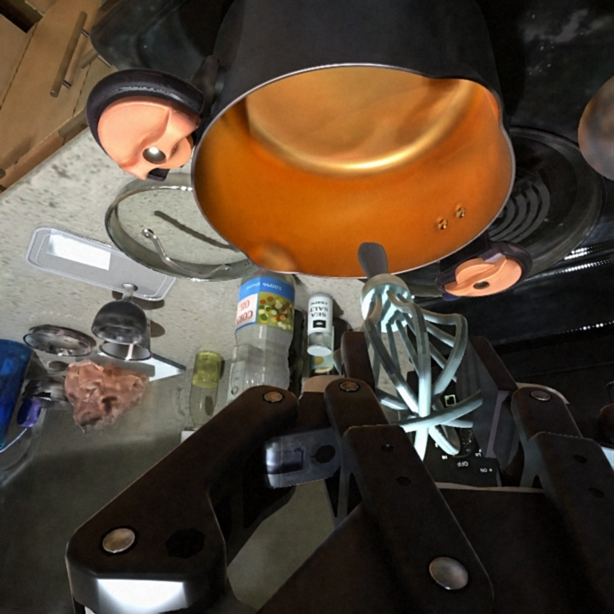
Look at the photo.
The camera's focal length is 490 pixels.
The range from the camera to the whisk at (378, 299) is 0.22 metres.
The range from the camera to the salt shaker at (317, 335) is 0.84 metres.
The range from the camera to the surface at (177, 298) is 0.91 metres.
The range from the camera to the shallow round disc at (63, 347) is 1.15 metres.
